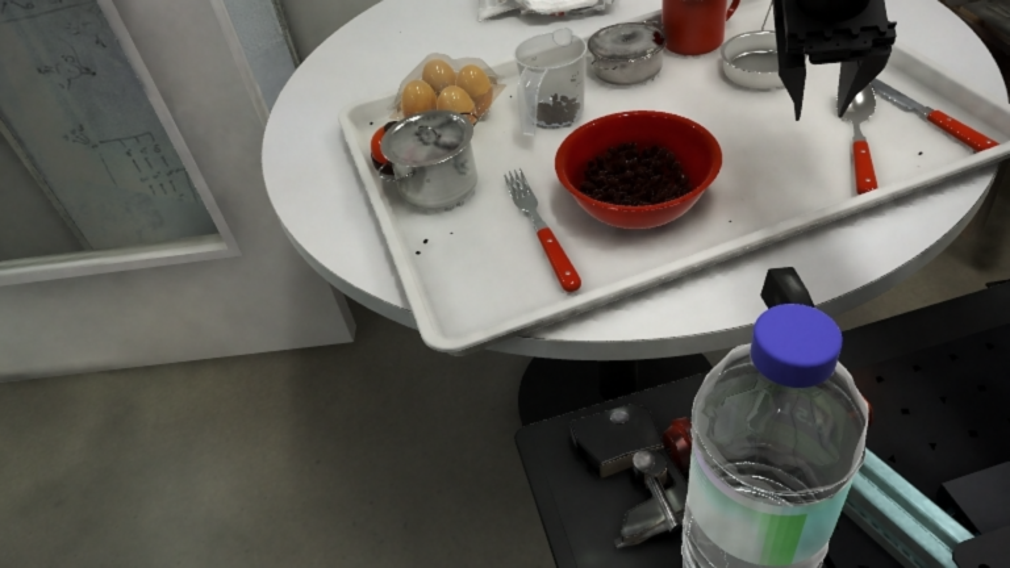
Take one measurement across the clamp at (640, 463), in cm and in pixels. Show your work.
True size ~ 8.0 cm
Edges: (625, 406), (660, 532)
Size in the image = sqrt((660 - 625)**2 + (532 - 406)**2) = 131 px
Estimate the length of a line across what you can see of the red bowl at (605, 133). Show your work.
True size ~ 15.8 cm
Edges: (554, 169), (720, 169)
Size in the image = 720 - 554 = 166 px
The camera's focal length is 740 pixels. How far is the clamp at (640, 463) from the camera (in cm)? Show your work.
Distance = focal length * true size / size in the image = 740 * 8.0 / 131 = 45.2 cm
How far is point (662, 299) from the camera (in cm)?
67.8
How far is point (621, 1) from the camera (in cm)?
110.0
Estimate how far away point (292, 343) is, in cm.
166.1
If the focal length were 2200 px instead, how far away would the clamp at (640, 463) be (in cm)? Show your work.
Distance = focal length * true size / size in the image = 2200 * 8.0 / 131 = 134.4 cm
